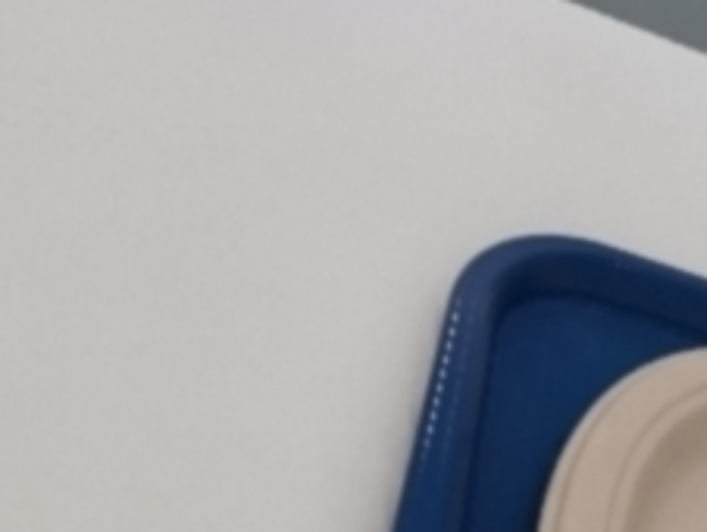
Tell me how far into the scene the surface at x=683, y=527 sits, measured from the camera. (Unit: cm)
18.6 centimetres
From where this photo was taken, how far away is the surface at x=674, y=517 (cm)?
18.8 centimetres
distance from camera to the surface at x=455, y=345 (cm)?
21.4 centimetres
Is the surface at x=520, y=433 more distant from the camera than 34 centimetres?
Nope
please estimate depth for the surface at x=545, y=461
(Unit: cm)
20.4 centimetres
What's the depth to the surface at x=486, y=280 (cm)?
24.0 centimetres
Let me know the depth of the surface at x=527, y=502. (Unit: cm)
19.2 centimetres
